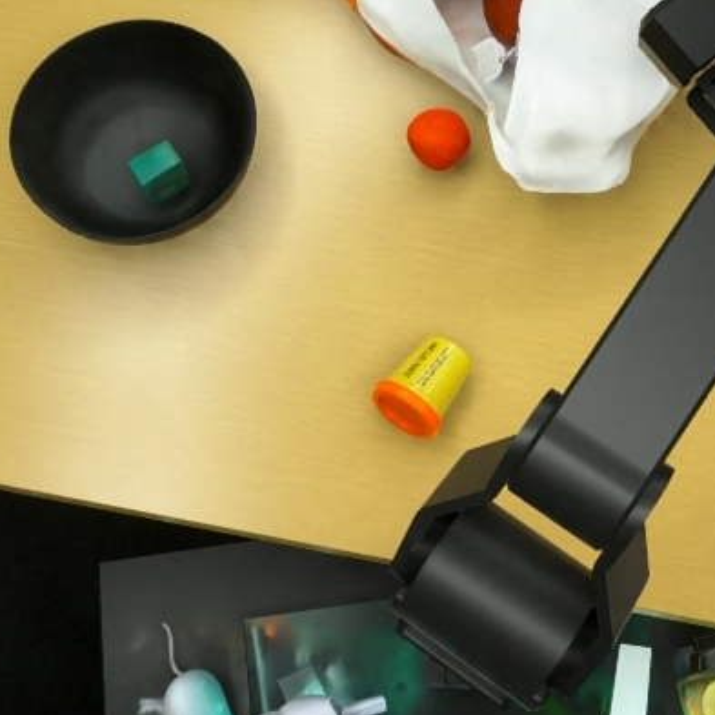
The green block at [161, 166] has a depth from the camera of 81.4 cm.
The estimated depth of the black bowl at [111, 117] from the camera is 86.1 cm.
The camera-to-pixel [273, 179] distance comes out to 85.1 cm.
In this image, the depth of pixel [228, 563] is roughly 85.6 cm.
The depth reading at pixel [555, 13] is 73.9 cm.
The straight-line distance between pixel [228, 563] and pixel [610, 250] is 36.0 cm.
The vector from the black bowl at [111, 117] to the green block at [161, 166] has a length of 7.9 cm.
